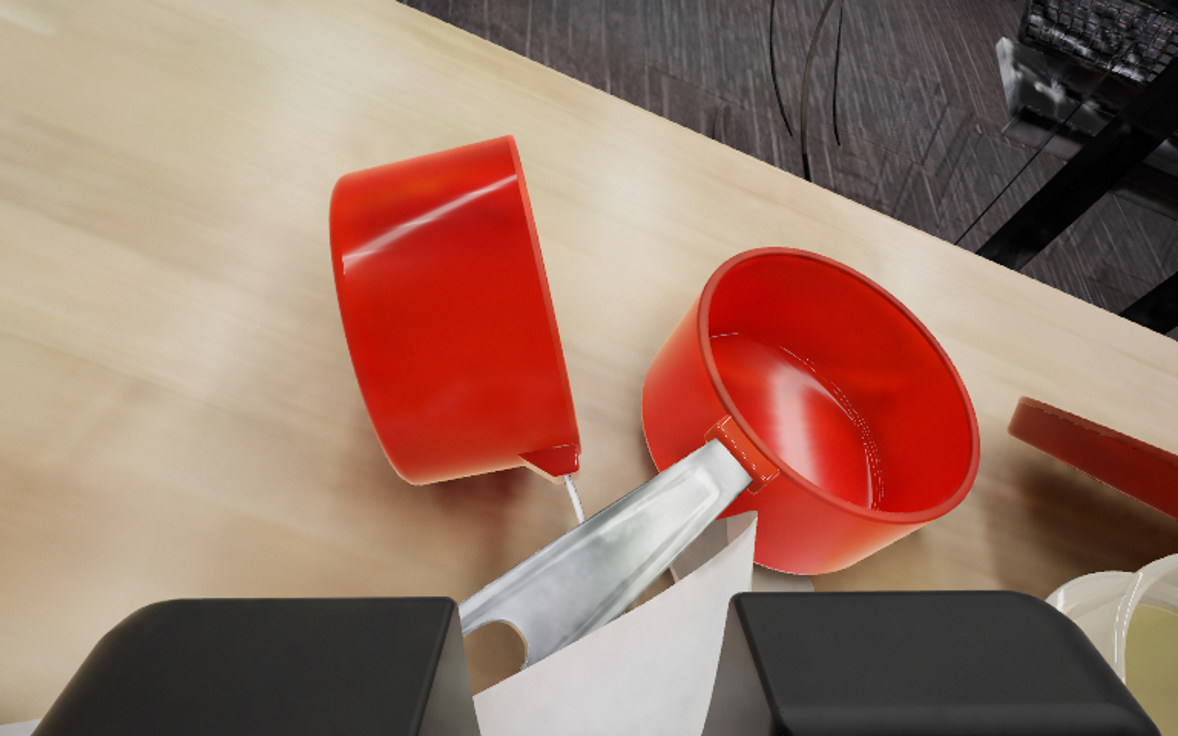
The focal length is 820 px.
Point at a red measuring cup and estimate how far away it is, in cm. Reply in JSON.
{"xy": [410, 333], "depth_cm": 13.1}
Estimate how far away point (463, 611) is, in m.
0.13
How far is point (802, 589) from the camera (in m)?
0.19
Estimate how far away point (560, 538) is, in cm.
14.1
